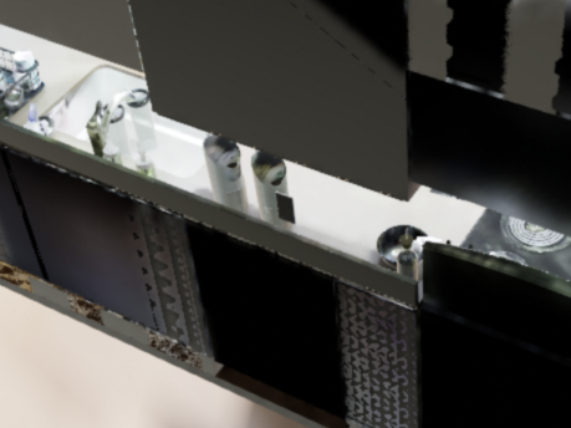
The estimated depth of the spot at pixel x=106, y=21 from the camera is 3.67m.
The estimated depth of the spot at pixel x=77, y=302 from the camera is 5.11m.
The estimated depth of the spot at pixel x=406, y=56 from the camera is 3.07m.
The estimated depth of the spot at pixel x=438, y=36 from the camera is 2.96m.
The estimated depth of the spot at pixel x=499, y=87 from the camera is 2.98m.
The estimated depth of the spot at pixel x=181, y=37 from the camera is 3.52m.
